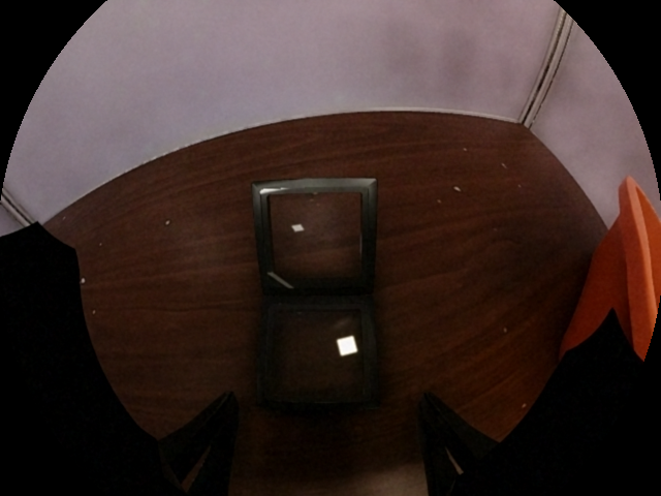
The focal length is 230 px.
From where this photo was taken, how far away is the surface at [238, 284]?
15.0cm

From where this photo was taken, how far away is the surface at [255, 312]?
14.0cm

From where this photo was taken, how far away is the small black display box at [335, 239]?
12.6cm

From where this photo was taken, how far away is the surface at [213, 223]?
17.7cm

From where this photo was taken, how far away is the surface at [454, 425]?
6.0cm

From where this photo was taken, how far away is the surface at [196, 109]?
24.0cm

